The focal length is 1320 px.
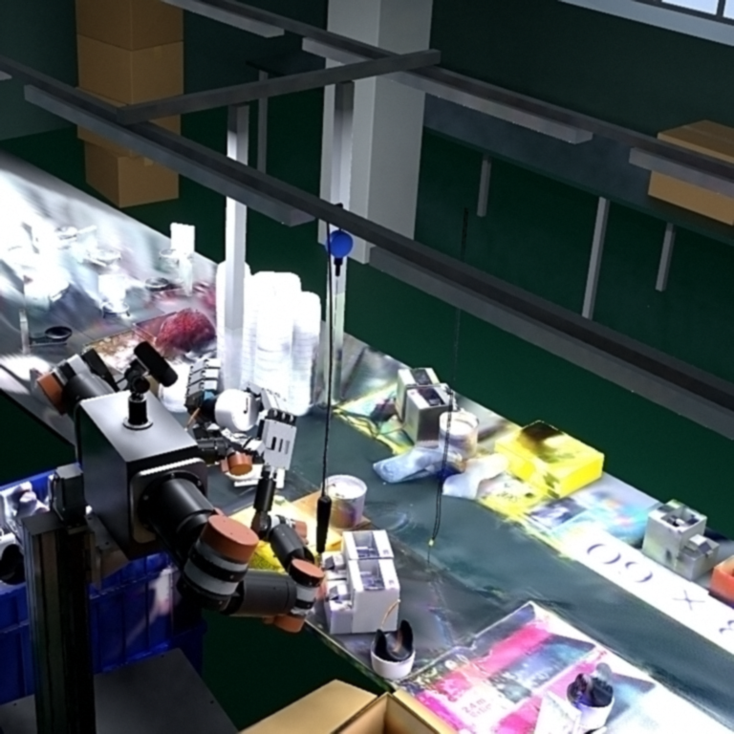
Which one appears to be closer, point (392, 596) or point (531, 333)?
point (531, 333)

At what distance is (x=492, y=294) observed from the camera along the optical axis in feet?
8.847

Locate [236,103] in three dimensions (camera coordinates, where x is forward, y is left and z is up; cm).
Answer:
(371.0, 36.8, 74.2)

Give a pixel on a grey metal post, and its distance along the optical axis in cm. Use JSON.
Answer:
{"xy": [234, 334], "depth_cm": 403.6}

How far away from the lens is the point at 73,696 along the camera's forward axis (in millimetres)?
3377

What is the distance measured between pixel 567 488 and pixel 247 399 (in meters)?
1.199

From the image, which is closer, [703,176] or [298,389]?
[703,176]

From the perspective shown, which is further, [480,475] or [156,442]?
[480,475]

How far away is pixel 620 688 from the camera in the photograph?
3303 mm

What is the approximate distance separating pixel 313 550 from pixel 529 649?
64.2 centimetres

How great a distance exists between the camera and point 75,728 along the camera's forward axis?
11.247ft

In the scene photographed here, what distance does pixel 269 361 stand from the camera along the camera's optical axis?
4228 millimetres

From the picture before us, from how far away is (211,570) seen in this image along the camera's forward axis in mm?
2817

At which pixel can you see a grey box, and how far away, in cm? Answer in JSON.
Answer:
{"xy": [674, 522], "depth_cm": 376.4}

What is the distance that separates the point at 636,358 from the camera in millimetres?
2465

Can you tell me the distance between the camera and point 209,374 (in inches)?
134.76

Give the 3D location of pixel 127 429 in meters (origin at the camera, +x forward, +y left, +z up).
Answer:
(3.136, 0.570, -0.149)

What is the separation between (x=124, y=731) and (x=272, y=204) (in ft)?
4.986

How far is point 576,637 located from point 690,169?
4.206ft
